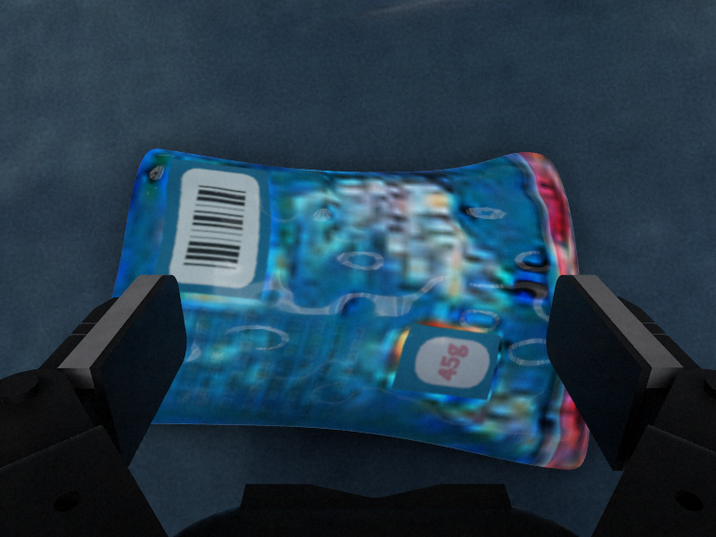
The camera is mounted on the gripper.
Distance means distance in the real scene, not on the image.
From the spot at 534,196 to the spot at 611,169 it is 0.05 meters.
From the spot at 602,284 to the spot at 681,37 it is 0.19 meters.
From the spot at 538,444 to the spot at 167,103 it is 0.21 meters.
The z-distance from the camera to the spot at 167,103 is 0.23 meters.
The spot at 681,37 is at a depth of 0.23 meters.
